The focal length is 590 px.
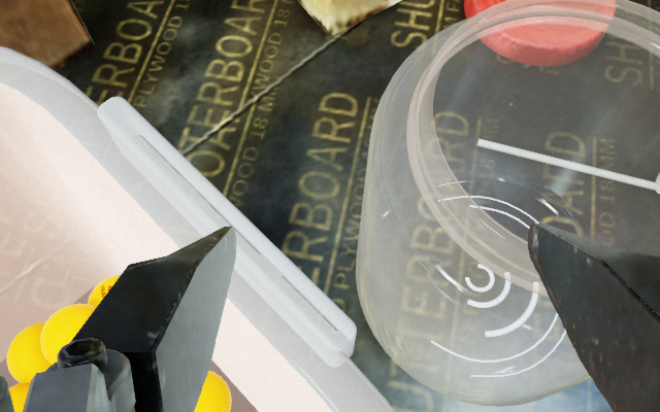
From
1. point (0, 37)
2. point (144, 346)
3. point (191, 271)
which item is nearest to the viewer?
point (144, 346)

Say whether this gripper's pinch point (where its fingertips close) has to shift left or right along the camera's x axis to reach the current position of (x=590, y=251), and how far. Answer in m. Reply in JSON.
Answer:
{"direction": "right", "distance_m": 0.034}

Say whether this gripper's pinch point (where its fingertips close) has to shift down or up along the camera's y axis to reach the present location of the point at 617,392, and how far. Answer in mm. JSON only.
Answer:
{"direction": "down", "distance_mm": 23}

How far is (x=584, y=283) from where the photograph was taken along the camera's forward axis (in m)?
0.103

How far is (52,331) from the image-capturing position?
0.346 metres

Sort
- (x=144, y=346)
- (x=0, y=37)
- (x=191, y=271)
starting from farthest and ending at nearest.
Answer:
1. (x=0, y=37)
2. (x=191, y=271)
3. (x=144, y=346)

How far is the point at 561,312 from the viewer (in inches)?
4.48

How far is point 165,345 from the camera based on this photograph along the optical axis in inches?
3.11

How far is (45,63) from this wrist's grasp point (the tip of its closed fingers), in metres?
0.453

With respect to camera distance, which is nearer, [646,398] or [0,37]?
[646,398]

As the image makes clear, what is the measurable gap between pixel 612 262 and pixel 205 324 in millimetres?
69

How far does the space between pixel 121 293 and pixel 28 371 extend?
0.324 m

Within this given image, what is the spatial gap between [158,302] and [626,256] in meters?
0.076

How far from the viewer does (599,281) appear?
0.318 ft

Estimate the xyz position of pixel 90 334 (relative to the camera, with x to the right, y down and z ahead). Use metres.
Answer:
(-0.032, 0.017, 0.079)

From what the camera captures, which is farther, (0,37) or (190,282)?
(0,37)

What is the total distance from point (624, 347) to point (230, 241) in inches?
3.06

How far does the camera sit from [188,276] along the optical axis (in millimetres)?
94

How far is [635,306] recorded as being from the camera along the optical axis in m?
0.085

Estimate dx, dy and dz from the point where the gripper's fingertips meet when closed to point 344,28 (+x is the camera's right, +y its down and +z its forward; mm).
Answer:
(2, -165, 389)

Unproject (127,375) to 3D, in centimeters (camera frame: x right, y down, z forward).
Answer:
(-2.4, 2.0, 6.9)

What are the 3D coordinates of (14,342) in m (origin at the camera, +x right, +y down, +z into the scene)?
(-0.197, 0.085, 0.368)

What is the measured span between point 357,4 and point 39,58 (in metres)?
0.269

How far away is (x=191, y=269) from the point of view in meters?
0.097

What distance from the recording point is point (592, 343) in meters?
0.100
